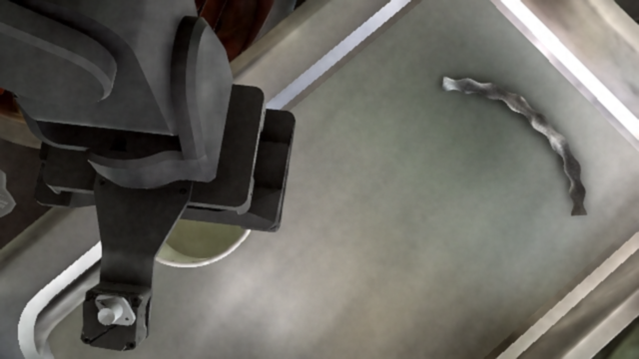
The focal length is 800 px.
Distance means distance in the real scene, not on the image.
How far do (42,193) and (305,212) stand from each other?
0.258 metres

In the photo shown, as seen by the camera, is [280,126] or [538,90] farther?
[538,90]

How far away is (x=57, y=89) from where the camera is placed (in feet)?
0.856

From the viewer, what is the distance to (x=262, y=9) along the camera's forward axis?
29.95 inches

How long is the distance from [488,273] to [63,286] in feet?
1.103

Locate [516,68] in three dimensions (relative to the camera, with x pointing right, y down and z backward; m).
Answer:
(0.162, -0.091, -0.653)

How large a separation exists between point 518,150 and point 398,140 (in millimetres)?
96

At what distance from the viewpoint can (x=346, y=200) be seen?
0.639 meters

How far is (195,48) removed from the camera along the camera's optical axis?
303 millimetres

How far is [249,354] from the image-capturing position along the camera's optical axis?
619 millimetres

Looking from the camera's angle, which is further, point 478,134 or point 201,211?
point 478,134

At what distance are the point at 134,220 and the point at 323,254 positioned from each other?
0.889ft

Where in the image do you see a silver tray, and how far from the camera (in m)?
(485, 90), 0.641 m

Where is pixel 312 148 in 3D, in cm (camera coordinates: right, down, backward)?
(-0.6, -2.6, -64.9)

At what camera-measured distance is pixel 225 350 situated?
2.035 ft

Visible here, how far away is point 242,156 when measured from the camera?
15.48 inches

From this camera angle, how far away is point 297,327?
2.037 ft

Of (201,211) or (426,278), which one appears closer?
(201,211)
